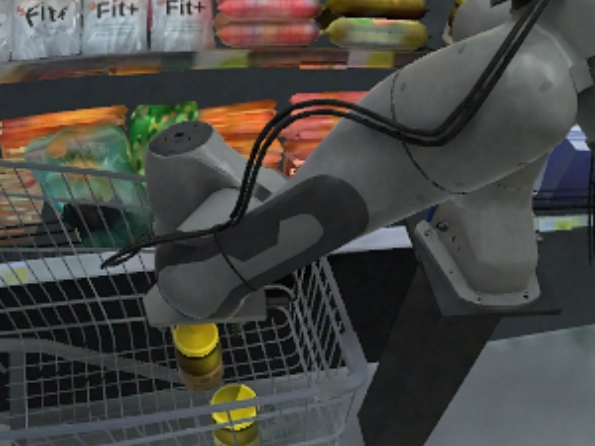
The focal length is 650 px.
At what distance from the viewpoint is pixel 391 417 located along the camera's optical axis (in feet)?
3.870

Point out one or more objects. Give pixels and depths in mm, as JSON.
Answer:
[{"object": "white protein pack", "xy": [185, 2], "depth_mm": 1123}, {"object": "honey jar", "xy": [193, 371], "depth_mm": 923}]

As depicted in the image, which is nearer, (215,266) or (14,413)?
(215,266)

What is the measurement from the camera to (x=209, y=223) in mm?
615

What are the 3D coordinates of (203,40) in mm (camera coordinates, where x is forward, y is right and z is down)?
(1125, -168, -324)

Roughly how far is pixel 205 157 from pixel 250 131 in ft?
2.073

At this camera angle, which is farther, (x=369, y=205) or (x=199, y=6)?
(x=199, y=6)

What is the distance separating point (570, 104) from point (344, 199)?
0.178 meters

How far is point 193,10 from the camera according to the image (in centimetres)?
112.2

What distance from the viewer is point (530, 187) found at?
0.873 metres

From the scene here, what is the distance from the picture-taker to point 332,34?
3.860ft

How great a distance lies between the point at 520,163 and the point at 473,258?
17.78 inches

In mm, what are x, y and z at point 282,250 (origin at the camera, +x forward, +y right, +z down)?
(531, -12, 22)

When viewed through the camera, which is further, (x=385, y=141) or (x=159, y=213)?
(x=159, y=213)

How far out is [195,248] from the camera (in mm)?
579

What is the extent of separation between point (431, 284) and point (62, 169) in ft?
1.716

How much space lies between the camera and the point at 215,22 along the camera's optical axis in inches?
45.87

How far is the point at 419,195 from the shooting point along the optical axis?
0.486 meters
